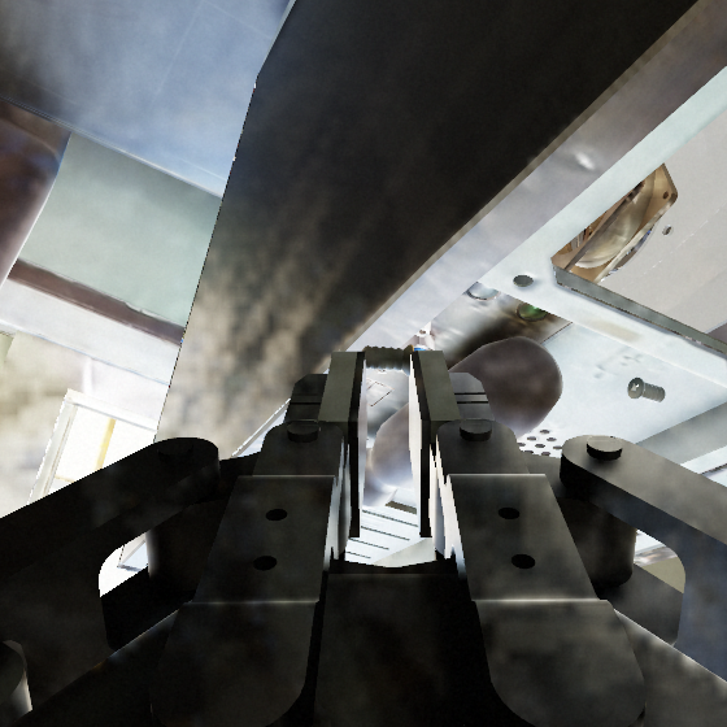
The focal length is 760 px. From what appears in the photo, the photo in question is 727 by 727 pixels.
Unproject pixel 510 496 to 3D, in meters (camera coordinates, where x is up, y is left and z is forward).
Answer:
(-0.016, -0.017, 0.090)

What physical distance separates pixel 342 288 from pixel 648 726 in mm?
166

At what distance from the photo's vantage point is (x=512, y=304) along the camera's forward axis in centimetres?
20.1

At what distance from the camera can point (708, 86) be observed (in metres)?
0.121

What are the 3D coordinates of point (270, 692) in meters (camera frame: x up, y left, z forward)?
(-0.025, 0.007, 0.059)

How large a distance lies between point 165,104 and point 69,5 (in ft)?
0.385

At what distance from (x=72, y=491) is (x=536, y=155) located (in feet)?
0.319

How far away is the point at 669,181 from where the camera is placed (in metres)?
0.377

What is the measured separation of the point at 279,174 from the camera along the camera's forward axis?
1.239 ft

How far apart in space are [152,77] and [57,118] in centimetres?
12.2

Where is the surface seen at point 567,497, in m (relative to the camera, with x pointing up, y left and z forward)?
(-0.019, -0.029, 0.108)

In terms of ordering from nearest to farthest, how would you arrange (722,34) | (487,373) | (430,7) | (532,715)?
(532,715), (722,34), (487,373), (430,7)

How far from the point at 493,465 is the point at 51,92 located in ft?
2.461

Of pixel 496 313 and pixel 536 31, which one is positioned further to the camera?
pixel 496 313

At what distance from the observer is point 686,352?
7.39 inches

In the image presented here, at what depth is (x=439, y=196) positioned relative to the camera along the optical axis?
0.176 meters

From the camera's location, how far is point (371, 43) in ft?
0.954

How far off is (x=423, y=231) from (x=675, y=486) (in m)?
0.094

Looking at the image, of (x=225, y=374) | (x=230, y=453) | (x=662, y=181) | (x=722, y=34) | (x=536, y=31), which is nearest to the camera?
(x=722, y=34)

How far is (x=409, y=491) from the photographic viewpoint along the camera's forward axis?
324 millimetres

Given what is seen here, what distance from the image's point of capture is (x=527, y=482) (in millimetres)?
93

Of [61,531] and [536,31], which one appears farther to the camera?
[536,31]

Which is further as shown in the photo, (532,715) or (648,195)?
(648,195)
